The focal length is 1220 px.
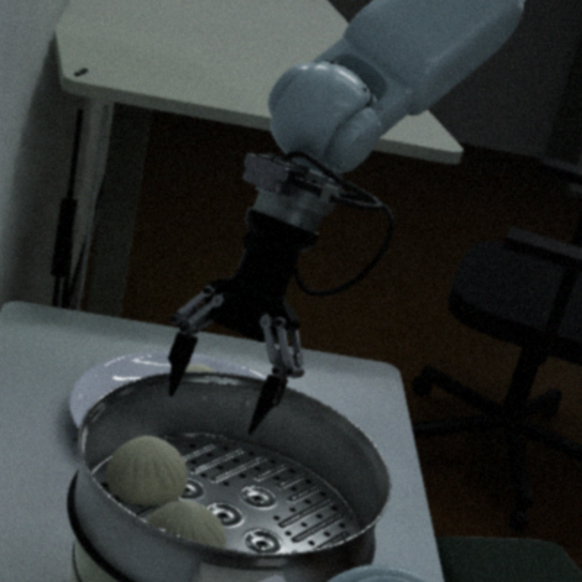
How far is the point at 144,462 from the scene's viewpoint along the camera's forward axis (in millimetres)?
1140

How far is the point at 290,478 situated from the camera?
1242 millimetres

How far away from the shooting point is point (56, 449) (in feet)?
4.772

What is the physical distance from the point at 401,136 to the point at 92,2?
2.197ft

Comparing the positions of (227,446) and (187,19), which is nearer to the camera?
(227,446)

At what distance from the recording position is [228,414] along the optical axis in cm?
128.0

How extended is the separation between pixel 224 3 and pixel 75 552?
1.454 m

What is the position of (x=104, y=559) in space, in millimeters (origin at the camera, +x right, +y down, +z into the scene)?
(-165, 237, 1067)

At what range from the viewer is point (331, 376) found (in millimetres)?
1755

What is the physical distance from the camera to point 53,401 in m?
1.548

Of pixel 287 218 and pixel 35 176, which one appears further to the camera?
pixel 35 176

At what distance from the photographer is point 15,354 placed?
5.354 feet

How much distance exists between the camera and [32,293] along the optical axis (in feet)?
7.574

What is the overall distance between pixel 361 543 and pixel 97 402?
0.287 metres

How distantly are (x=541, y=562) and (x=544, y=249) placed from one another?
25.74 inches

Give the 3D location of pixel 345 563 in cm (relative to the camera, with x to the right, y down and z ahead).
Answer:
(4.9, 24.3, 107.5)
